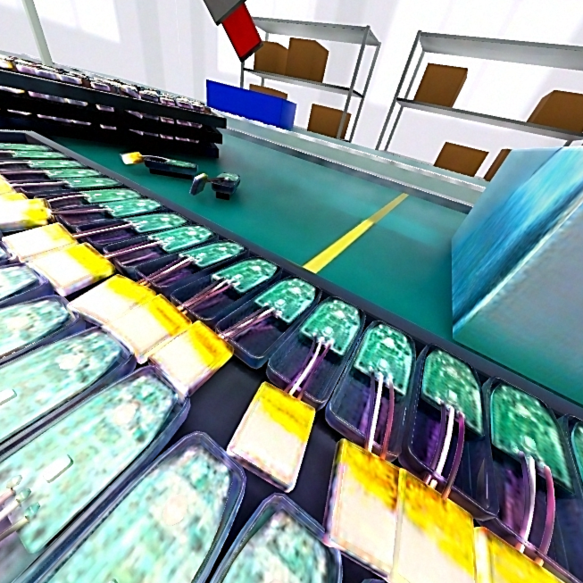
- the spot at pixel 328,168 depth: 45.7 centimeters
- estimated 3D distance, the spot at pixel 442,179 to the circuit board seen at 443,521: 88.8 centimeters
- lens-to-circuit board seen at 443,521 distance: 4.7 centimeters
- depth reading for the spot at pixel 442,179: 69.3 centimeters
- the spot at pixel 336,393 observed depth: 6.5 centimeters
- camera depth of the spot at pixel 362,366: 7.3 centimeters
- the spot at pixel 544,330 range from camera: 9.5 centimeters
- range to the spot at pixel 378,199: 32.9 centimeters
